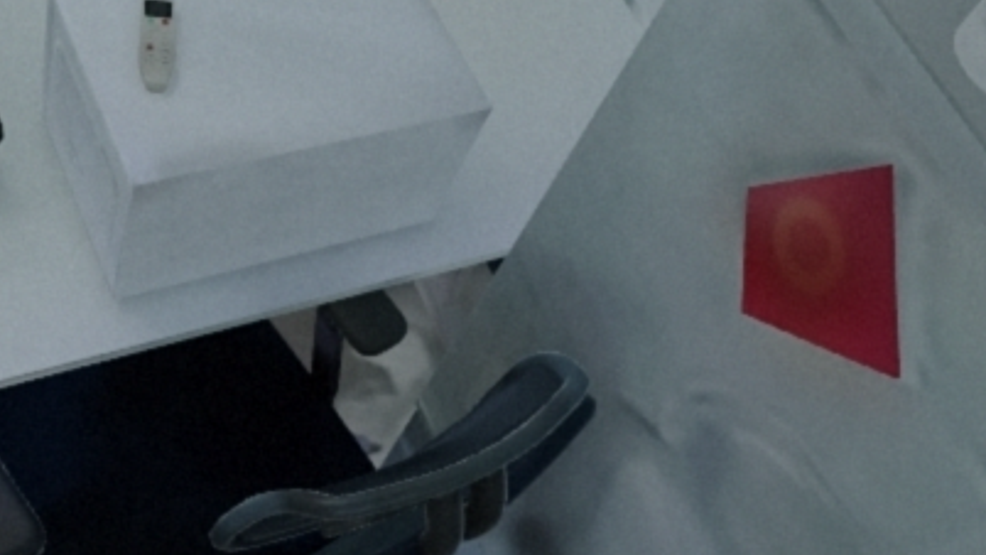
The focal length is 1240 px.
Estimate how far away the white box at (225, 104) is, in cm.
151.2
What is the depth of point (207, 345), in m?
1.786
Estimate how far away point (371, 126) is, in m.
1.411
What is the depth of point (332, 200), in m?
1.505
